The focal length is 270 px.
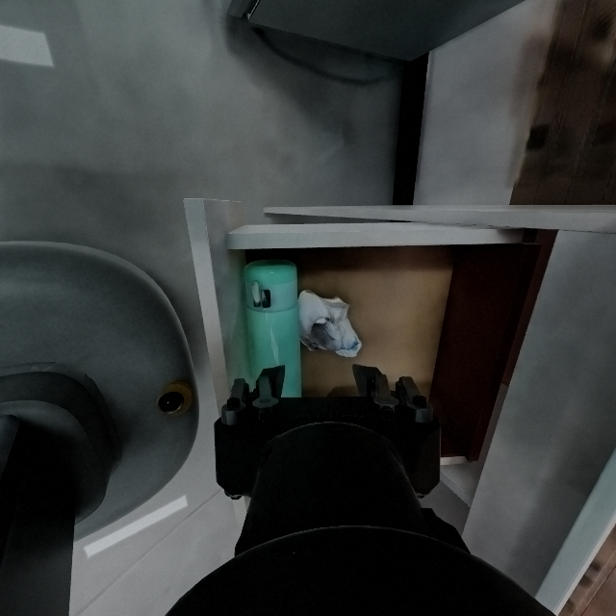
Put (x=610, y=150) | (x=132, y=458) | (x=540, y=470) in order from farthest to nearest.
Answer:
(x=610, y=150) → (x=132, y=458) → (x=540, y=470)

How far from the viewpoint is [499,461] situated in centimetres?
28.6

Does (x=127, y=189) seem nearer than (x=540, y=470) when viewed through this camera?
No

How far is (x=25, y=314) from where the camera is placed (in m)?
0.360

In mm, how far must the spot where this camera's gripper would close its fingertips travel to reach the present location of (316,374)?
193

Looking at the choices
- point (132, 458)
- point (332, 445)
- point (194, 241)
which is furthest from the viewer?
point (132, 458)

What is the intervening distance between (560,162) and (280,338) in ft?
2.492

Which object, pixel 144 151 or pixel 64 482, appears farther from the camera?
pixel 144 151

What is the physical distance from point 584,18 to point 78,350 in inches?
43.50

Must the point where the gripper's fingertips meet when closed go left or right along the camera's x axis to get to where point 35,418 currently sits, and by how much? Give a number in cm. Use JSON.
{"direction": "left", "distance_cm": 35.0}

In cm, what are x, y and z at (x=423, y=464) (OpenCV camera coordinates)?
(4.2, 5.7, 9.8)

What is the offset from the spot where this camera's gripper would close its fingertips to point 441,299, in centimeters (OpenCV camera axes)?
(18.1, -6.2, 15.5)

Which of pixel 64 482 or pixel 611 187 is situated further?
pixel 611 187

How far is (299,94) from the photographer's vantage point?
0.690 m

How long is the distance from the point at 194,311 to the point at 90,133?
1.388 ft

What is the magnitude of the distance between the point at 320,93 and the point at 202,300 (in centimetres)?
77.1

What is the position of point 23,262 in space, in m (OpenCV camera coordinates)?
(-0.387, -0.062, 0.365)

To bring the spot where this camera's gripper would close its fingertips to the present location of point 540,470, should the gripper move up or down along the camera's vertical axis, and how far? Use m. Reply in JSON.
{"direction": "down", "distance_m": 0.102}

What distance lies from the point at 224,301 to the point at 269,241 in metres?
0.067

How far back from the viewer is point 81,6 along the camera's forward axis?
0.471 metres

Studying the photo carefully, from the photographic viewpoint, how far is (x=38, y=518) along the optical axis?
0.282 metres

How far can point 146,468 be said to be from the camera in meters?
0.514

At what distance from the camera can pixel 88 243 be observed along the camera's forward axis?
22.67 inches

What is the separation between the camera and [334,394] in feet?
1.405

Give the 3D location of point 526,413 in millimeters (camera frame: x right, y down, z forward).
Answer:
(206, 100, 254)

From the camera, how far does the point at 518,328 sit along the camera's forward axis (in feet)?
1.678

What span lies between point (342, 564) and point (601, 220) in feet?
0.891
